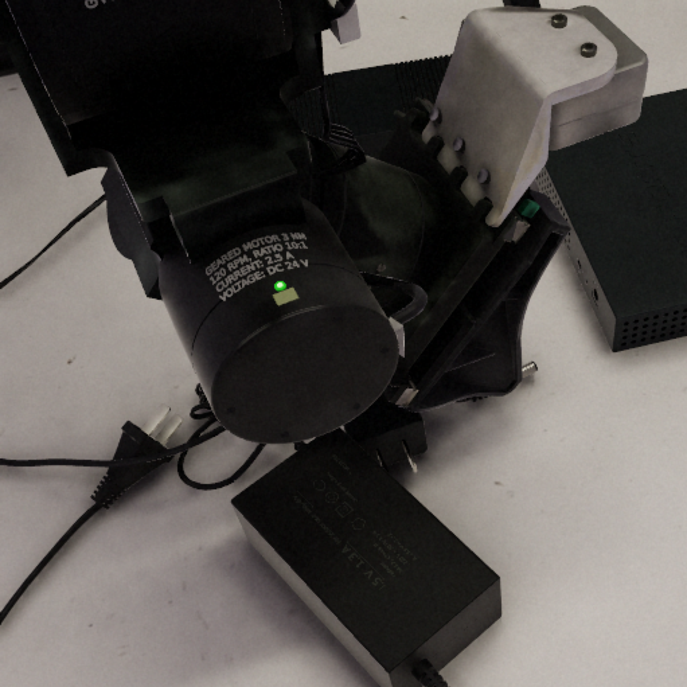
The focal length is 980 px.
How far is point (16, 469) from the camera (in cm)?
48.0
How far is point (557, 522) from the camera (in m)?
0.44
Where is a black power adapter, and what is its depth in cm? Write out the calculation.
Position in the image: (363, 537)
Opposite edges: (283, 460), (459, 653)
Size in the image = sqrt((459 - 283)^2 + (653 - 460)^2) = 261 px
Actual size: about 11.1 cm
Depth = focal length * actual size / size in the image = 980 * 11.1 / 261 = 41.7 cm
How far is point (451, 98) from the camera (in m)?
0.36
